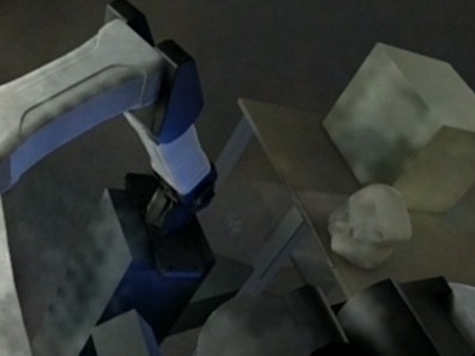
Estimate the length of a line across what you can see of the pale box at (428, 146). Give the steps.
True size ≈ 35.6 cm
Edge pixels: (353, 77), (471, 186)
Apparent size = sqrt((471 - 353)^2 + (186 - 77)^2) = 161 px
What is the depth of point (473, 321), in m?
0.41
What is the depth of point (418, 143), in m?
1.39
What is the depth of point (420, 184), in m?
1.48
